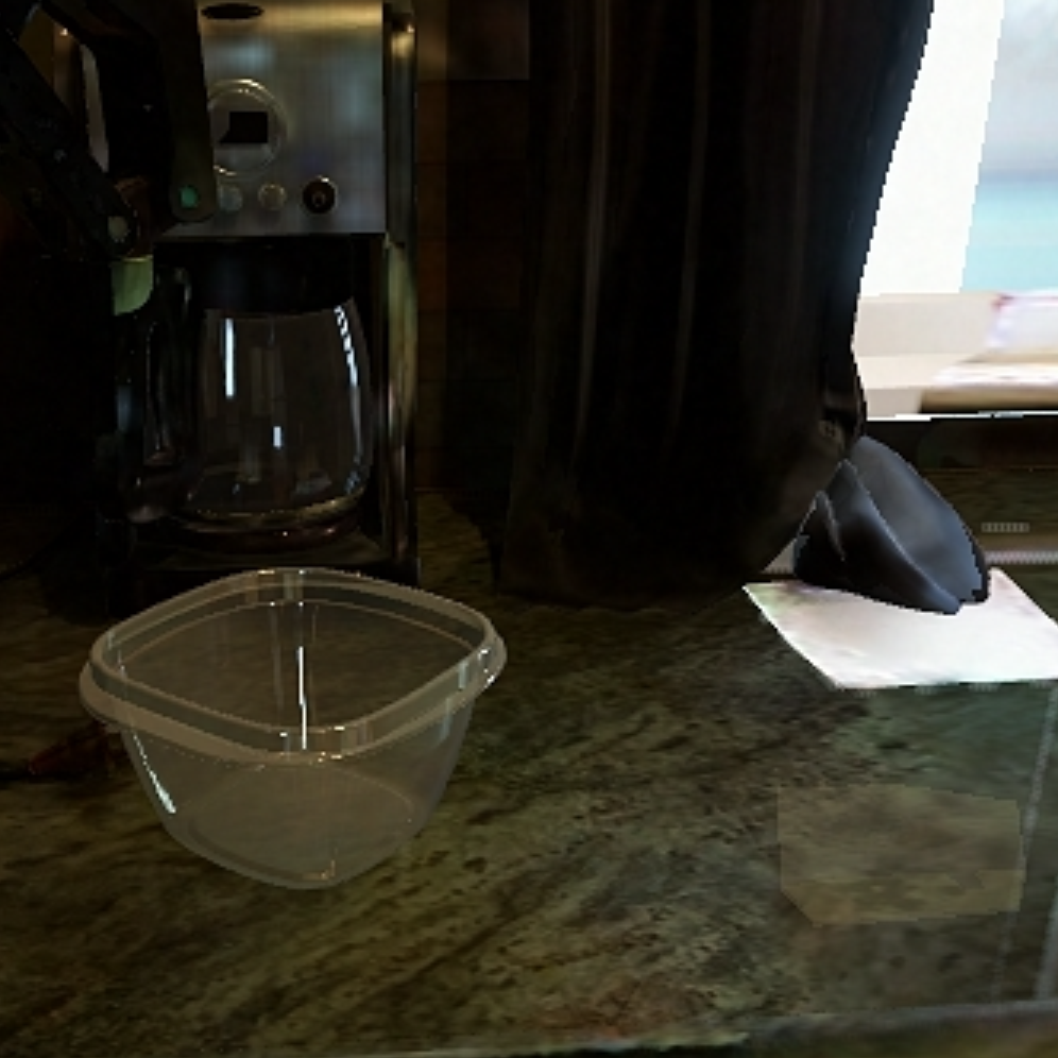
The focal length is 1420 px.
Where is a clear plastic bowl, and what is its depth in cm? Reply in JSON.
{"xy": [342, 763], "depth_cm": 54.5}
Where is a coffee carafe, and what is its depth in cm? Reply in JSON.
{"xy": [297, 409], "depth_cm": 82.5}
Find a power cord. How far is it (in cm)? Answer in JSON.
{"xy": [84, 740], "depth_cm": 67.2}
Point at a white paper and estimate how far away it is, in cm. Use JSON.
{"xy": [852, 629], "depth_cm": 82.5}
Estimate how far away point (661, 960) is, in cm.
54.5
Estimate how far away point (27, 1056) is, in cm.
50.0
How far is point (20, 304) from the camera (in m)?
0.994
